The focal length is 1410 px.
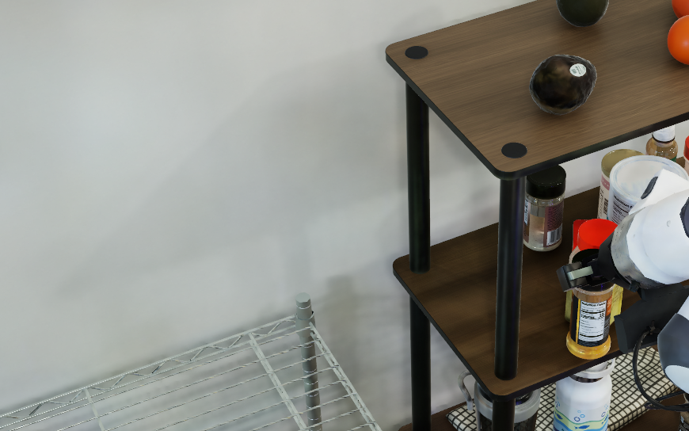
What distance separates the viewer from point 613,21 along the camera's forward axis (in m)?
1.760

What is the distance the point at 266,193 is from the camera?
1.942 metres

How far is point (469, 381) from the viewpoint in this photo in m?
2.349

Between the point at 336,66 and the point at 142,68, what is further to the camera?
the point at 336,66

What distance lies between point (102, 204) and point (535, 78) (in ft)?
1.976

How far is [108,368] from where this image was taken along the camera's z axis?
1994 millimetres

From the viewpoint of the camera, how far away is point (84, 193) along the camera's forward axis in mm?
1813

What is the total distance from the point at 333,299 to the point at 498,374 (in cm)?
40.3

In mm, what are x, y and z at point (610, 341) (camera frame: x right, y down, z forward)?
(334, 159, 1773)

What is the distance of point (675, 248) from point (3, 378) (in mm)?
966

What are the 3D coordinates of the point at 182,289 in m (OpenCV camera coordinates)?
(-0.226, 0.103, 1.972)

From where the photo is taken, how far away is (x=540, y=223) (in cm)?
192.7

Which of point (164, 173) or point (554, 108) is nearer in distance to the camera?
point (554, 108)

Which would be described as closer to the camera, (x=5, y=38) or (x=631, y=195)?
(x=5, y=38)

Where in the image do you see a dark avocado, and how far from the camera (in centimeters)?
[568,79], 156.5 centimeters

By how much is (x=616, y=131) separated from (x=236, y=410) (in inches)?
32.84

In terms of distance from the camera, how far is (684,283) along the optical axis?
1.898 meters

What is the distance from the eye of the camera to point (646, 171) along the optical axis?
6.114 ft
